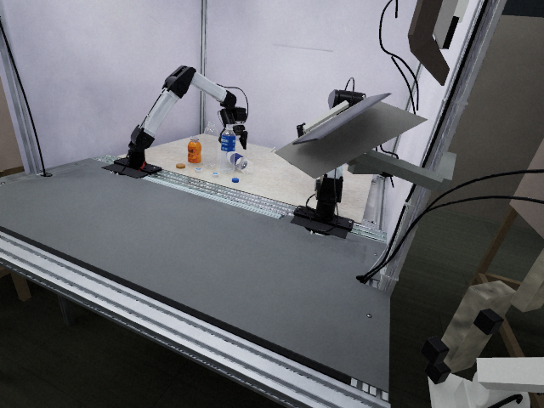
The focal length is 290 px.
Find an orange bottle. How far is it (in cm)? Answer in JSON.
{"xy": [195, 143], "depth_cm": 128.6}
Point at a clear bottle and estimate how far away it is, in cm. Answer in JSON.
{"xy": [243, 163], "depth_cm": 126.4}
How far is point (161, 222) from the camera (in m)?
0.83
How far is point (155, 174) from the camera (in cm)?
115.8
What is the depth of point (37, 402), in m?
1.05
